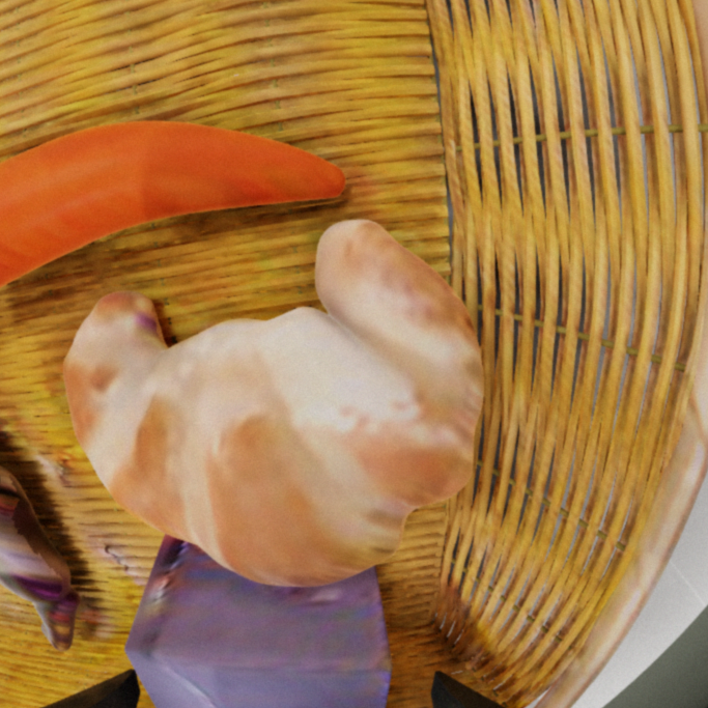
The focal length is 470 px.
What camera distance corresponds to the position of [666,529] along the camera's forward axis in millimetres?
86

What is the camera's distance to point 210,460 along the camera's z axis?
8.9 cm

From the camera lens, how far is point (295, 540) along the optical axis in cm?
9.0

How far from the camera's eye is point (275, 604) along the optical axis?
0.357ft

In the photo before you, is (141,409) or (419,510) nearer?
(141,409)

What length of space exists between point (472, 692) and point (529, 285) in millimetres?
105

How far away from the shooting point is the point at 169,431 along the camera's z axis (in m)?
0.092

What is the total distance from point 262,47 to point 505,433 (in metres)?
0.121

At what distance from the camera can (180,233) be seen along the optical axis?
111 millimetres

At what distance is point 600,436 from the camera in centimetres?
9.9

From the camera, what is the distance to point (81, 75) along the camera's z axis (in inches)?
3.68

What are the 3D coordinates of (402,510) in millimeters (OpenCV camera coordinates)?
(12, 36, 105)

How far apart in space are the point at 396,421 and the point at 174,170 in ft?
0.227

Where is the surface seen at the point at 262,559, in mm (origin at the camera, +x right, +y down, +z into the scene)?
(-19, 44, 91)

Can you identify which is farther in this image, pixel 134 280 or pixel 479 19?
pixel 134 280

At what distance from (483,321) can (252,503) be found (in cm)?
7.3

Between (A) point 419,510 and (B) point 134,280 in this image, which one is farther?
(A) point 419,510
